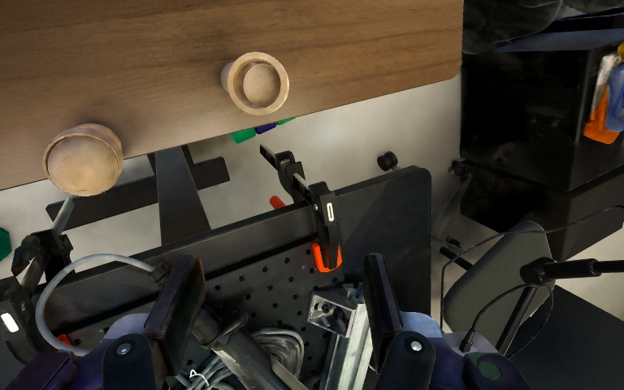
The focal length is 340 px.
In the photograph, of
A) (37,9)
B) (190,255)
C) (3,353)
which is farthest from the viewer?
(3,353)

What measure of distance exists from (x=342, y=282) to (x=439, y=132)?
111.2cm

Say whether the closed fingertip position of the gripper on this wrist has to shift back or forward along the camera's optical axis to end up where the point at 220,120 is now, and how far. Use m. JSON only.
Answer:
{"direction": "forward", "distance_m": 0.180}

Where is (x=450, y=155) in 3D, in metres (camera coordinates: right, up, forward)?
(0.575, 0.164, 1.426)

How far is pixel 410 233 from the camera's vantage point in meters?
0.45

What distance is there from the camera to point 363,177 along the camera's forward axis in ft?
4.21

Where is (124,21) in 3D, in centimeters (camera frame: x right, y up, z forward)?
(-14.7, 13.6, 27.0)

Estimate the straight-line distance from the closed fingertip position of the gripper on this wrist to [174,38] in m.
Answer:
0.24

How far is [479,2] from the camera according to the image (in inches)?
41.87

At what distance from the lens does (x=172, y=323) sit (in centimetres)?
10.9

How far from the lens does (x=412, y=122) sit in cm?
128.8

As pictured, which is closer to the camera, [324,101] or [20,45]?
[20,45]

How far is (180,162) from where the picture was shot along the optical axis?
73.5 centimetres

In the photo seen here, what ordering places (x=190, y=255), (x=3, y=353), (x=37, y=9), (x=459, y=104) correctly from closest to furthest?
1. (x=190, y=255)
2. (x=37, y=9)
3. (x=3, y=353)
4. (x=459, y=104)

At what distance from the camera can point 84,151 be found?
22.6cm

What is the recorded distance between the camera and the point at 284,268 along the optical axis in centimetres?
37.1

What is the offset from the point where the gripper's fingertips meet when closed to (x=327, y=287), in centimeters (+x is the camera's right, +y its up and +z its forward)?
(3.0, -8.0, 26.0)

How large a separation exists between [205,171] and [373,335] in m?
0.87

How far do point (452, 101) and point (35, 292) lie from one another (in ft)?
4.52

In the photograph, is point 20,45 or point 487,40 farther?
point 487,40

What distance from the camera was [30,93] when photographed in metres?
0.26

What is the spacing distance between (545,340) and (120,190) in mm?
1410

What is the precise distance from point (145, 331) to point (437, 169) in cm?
144.5

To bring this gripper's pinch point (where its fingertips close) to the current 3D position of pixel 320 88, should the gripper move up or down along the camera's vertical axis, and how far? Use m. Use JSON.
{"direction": "up", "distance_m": 0.138}

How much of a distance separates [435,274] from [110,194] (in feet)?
4.61

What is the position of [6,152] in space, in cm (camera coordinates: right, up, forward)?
(-23.9, 3.3, 26.9)

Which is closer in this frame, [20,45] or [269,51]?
[20,45]
